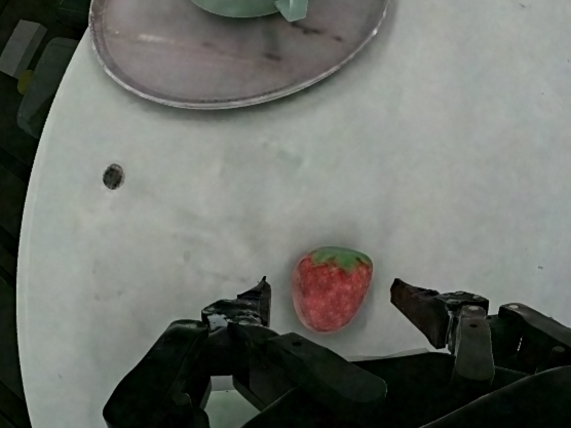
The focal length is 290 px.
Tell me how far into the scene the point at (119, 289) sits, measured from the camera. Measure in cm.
The range from the camera to the point at (119, 289) is 20.6 centimetres.
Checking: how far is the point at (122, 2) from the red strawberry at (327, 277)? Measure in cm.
Measured point to point, the point at (122, 2) and the red strawberry at (327, 277) are 28.8 centimetres apart.
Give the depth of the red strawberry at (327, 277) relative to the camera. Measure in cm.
The depth of the red strawberry at (327, 277) is 15.9 centimetres.
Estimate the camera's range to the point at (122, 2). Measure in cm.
The camera is separated from the point at (122, 2) by 18.7 centimetres.
